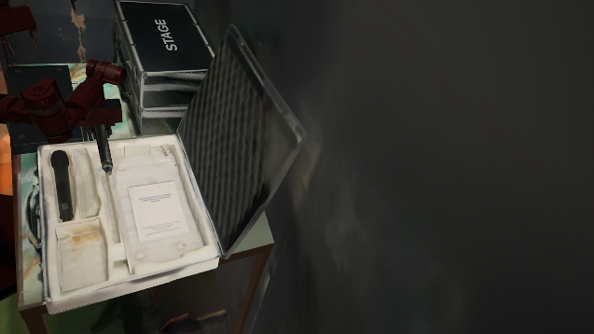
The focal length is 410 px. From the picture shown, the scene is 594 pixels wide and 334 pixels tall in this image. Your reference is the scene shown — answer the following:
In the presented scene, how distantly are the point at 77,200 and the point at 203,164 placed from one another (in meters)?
0.405

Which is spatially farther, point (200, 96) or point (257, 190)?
point (200, 96)

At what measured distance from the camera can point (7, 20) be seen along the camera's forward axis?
4.701ft

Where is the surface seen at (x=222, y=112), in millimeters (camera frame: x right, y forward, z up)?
(-250, 1348, 181)

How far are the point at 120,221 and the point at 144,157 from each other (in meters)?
0.313

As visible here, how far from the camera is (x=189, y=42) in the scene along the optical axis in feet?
5.446

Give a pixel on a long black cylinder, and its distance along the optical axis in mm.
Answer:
(103, 134), 1415 mm

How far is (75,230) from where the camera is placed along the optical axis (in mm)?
1234

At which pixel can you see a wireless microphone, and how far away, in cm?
(64, 203), 125.4 cm

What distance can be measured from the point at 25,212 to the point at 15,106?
0.404 m

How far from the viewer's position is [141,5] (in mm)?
1793

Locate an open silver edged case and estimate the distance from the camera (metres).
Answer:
(226, 118), 1.325 metres

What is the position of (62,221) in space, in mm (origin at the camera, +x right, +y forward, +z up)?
(-725, 1250, -168)

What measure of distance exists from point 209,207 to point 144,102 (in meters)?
0.486

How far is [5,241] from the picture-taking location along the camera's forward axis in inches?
73.97

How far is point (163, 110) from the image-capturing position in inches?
61.88

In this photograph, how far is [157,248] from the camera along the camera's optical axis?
1.280m

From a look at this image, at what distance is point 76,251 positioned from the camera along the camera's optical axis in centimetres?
120.9

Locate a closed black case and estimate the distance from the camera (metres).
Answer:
[173,75], 1.483 metres

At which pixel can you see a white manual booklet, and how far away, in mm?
[158,209], 1385 mm
